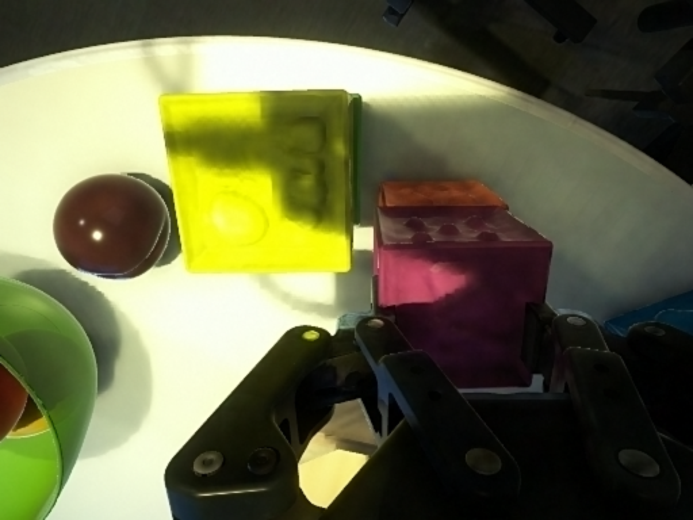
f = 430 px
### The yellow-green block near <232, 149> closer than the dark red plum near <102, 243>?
Yes

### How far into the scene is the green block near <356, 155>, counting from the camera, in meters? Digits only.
0.177

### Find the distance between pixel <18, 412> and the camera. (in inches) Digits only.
7.8

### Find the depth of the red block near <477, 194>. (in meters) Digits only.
0.211

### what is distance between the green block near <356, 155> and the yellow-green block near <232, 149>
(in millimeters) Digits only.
63

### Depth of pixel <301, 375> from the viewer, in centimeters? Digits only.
10.7

